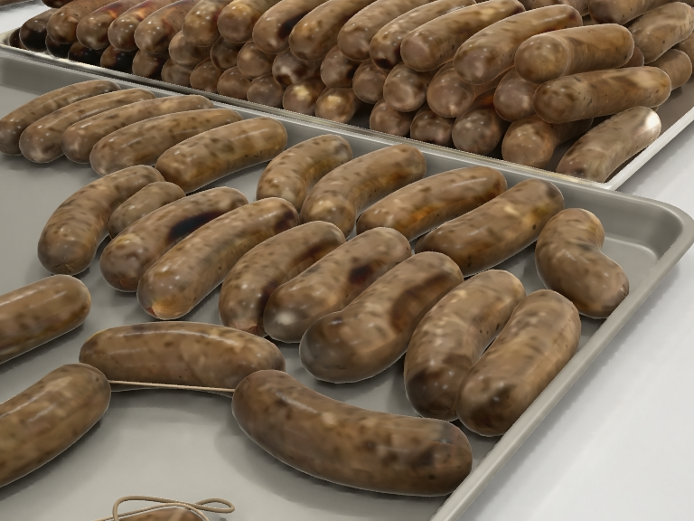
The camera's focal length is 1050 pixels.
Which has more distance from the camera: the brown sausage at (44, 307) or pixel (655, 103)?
That's pixel (655, 103).

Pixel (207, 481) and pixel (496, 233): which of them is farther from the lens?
Pixel (496, 233).

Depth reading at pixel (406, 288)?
Pixel (406, 288) sits about 52.0 centimeters away.

